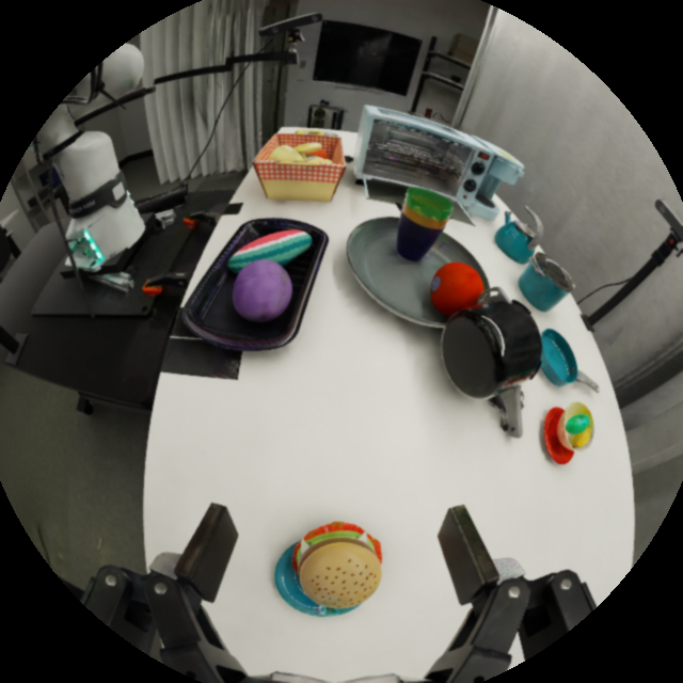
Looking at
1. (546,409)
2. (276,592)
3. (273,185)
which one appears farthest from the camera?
(273,185)

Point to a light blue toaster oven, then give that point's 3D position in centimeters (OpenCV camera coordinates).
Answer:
[381,156], at (11.7, -53.9, 59.7)

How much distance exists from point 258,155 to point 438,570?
715 mm

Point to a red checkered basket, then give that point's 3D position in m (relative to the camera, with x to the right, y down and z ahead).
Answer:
[274, 173], at (-0.130, -0.327, 0.408)

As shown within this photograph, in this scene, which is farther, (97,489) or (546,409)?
(97,489)

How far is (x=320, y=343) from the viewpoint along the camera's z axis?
0.31 m

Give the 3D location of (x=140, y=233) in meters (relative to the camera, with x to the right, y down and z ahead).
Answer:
(-0.398, -0.214, 0.359)

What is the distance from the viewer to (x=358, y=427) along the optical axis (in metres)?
0.27

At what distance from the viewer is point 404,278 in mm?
390

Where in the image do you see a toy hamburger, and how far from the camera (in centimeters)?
(324,572), 12.9 centimeters

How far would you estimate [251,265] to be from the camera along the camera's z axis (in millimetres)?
281

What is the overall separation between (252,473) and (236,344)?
0.453 feet

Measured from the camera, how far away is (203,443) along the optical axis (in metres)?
0.23

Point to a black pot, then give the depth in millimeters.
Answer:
(510, 352), 218 millimeters

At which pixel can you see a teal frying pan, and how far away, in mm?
[557,348], 380 mm

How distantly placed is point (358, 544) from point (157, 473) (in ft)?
0.71

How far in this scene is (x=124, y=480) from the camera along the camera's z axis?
705mm

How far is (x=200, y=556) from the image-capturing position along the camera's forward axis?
5.1 cm

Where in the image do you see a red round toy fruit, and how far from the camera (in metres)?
(453, 278), 0.314 metres

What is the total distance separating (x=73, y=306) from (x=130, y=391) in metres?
0.28

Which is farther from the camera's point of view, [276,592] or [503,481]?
[503,481]

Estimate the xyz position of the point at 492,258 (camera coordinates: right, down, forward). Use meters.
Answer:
(0.347, -0.190, 0.492)

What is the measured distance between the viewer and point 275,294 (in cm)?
27.2
